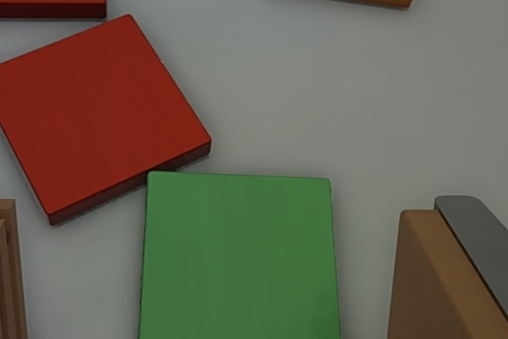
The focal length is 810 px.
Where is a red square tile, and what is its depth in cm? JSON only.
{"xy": [95, 87], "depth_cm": 11.4}
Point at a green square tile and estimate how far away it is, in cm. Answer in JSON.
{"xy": [214, 269], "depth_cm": 10.1}
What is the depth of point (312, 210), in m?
0.11
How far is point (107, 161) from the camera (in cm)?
10.8
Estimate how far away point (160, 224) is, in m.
0.10
